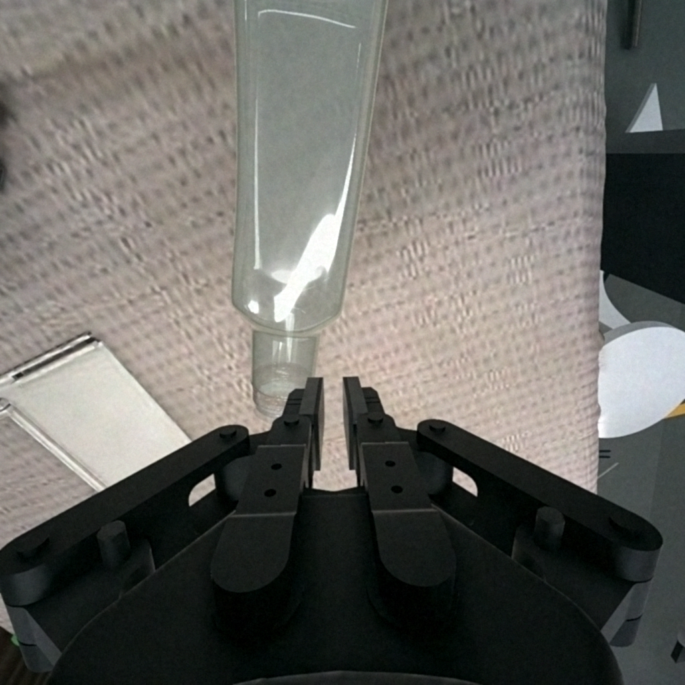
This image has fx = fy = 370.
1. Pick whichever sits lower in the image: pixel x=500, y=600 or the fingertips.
Pixel x=500, y=600.
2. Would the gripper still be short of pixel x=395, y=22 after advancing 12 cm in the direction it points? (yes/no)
No.
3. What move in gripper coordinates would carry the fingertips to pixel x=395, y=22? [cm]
Right 3.1 cm; up 16.7 cm; forward 7.1 cm.
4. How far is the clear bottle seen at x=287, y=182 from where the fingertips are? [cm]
9.3 cm.
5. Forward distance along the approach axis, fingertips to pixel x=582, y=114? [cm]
8.3 cm.
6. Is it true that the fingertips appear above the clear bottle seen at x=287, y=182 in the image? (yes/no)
No.
